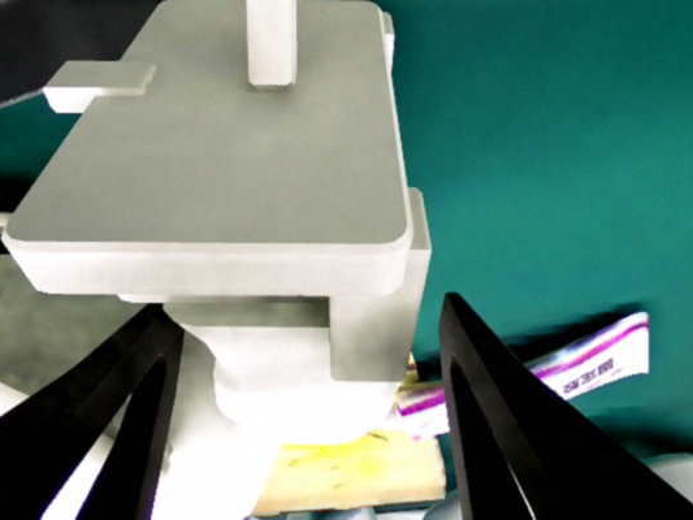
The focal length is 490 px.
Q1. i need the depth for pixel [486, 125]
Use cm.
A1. 16.3

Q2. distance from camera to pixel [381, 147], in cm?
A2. 8.2

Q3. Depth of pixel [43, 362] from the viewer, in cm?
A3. 13.5

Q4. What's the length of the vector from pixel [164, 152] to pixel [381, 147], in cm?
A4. 3.6

